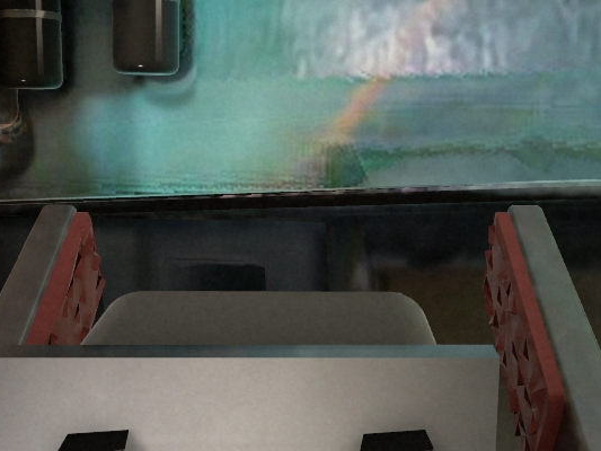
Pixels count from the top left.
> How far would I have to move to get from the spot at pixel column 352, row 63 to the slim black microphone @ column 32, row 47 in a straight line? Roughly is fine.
10 centimeters
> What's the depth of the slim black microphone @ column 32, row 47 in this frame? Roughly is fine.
28 centimeters
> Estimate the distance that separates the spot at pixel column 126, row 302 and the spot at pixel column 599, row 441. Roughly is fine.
6 centimeters
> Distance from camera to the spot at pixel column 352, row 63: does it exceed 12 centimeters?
yep
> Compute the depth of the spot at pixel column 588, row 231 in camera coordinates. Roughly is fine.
23 centimeters
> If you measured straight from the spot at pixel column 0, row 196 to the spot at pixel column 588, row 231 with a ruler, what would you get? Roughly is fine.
20 centimeters
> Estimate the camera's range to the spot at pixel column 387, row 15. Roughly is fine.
26 centimeters
